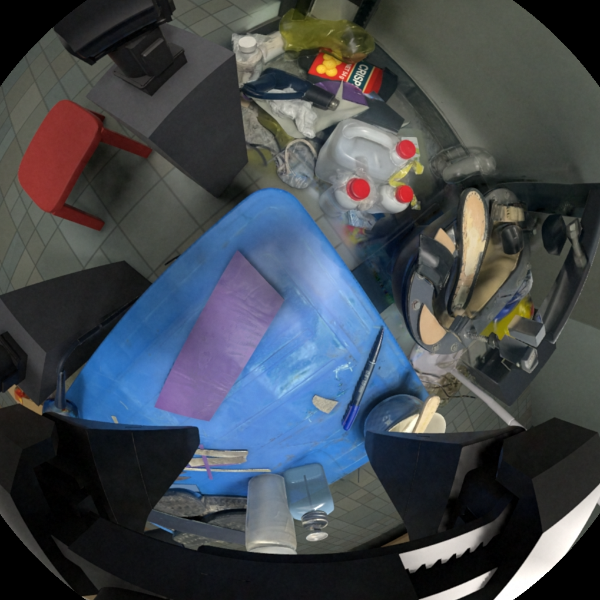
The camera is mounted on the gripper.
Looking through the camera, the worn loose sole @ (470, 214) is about 0.36 meters away.
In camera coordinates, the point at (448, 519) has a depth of 0.05 meters.
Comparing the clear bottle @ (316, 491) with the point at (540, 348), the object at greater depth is the point at (540, 348).
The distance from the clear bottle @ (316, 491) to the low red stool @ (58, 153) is 0.86 meters.
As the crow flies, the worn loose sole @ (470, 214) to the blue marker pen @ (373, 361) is 0.32 meters.
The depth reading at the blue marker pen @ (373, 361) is 0.29 meters.
